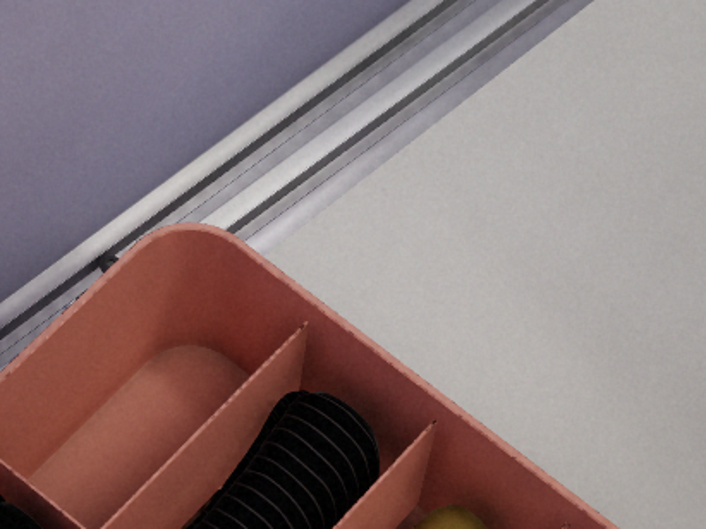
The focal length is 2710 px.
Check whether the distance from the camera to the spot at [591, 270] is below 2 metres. yes
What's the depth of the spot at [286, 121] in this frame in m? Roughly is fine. approximately 1.16 metres
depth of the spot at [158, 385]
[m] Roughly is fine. approximately 1.03 metres
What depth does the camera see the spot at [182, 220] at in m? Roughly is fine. approximately 1.13 metres
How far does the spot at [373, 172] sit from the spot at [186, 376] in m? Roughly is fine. approximately 0.12 metres
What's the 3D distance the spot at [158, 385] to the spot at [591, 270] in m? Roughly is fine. approximately 0.18 metres
